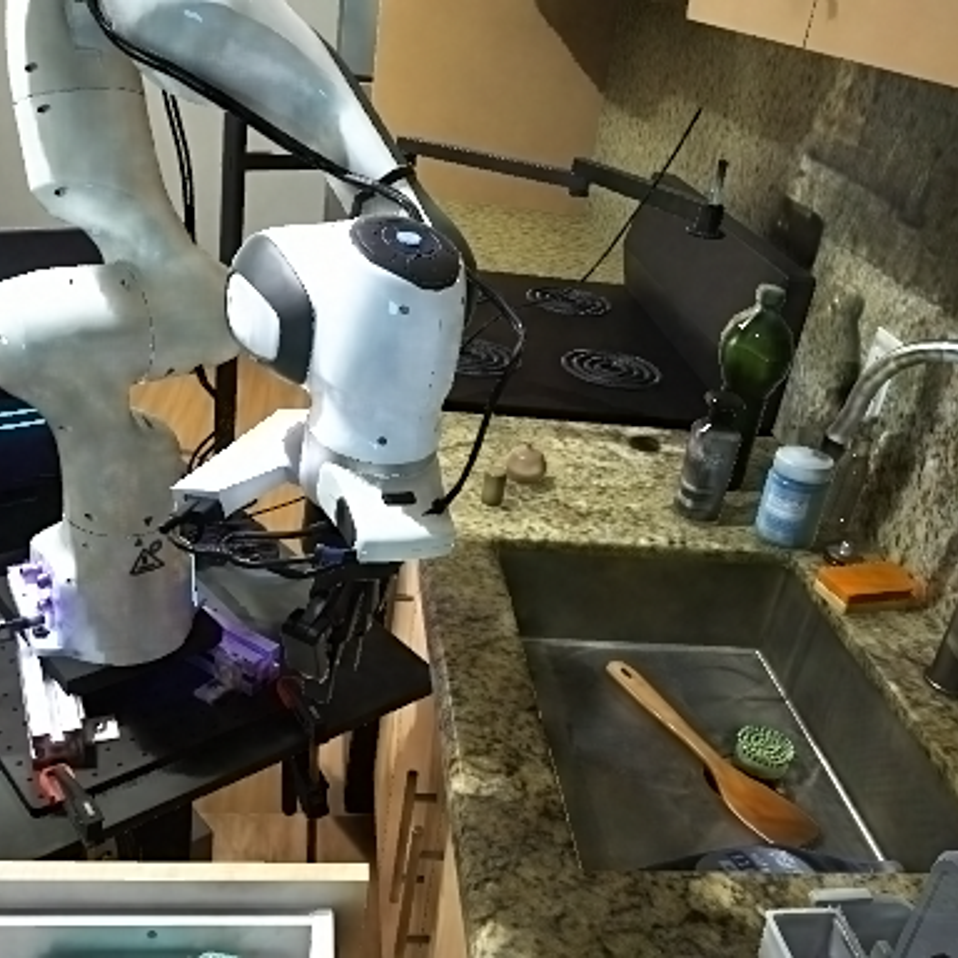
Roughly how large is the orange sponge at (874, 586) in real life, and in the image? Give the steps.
Real size ≈ 10.7 cm
Endpoints: (818, 593), (907, 583)
Apparent size = √((907 − 818)² + (593 − 583)²) = 90 px
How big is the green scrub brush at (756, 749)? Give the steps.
Real size ≈ 6.0 cm
Endpoints: (735, 743), (788, 760)
Apparent size = √((788 − 735)² + (760 − 743)²) = 56 px
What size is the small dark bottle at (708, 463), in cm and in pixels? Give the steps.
Real size ≈ 15.5 cm
Endpoints: (694, 521), (722, 409)
Apparent size = √((722 − 694)² + (521 − 409)²) = 115 px
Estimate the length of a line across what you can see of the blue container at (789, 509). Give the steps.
Real size ≈ 7.6 cm
Endpoints: (761, 503), (820, 517)
Apparent size = √((820 − 761)² + (517 − 503)²) = 61 px
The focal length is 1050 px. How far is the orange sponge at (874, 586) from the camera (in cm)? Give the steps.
Depth = focal length × real size ÷ apparent size = 1050 × 10.7 ÷ 90 = 124.8 cm
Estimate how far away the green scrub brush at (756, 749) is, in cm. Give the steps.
Depth = focal length × real size ÷ apparent size = 1050 × 6.0 ÷ 56 = 112.5 cm
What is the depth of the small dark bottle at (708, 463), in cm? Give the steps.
Depth = focal length × real size ÷ apparent size = 1050 × 15.5 ÷ 115 = 141.5 cm
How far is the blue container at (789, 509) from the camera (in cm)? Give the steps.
Depth = focal length × real size ÷ apparent size = 1050 × 7.6 ÷ 61 = 130.8 cm
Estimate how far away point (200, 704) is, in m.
1.100
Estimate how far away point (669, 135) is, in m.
2.319
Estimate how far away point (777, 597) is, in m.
1.373
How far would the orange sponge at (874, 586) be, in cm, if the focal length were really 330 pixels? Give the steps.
Depth = focal length × real size ÷ apparent size = 330 × 10.7 ÷ 90 = 39.2 cm
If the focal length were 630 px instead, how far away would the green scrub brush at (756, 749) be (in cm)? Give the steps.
Depth = focal length × real size ÷ apparent size = 630 × 6.0 ÷ 56 = 67.5 cm
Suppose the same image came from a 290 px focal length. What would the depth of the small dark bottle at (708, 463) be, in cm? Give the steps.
Depth = focal length × real size ÷ apparent size = 290 × 15.5 ÷ 115 = 39.1 cm
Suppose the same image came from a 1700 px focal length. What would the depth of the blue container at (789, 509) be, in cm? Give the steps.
Depth = focal length × real size ÷ apparent size = 1700 × 7.6 ÷ 61 = 211.8 cm
